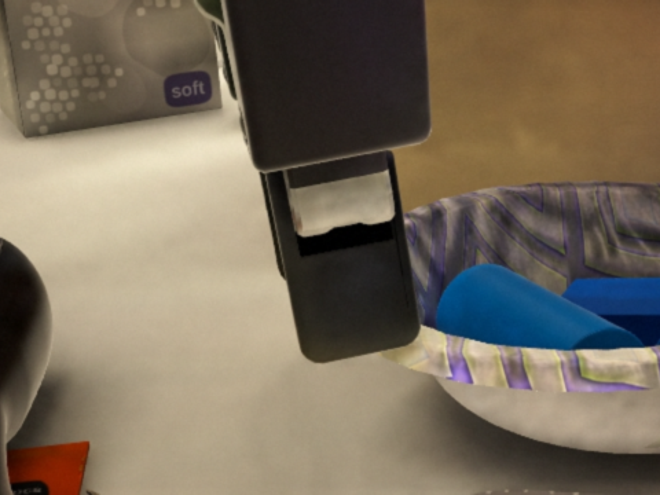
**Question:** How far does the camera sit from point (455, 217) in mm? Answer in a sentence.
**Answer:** It's 375 mm away.

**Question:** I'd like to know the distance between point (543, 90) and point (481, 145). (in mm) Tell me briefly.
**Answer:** Roughly 30 mm in a straight line.

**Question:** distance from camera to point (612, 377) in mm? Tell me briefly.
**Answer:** Close to 260 mm.

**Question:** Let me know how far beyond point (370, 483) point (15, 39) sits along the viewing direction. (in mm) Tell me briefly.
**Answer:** by 398 mm

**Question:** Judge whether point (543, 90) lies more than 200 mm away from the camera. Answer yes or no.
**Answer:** Yes.

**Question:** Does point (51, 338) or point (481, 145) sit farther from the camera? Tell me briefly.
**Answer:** point (481, 145)

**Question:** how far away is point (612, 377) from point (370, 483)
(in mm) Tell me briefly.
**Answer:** Around 70 mm.

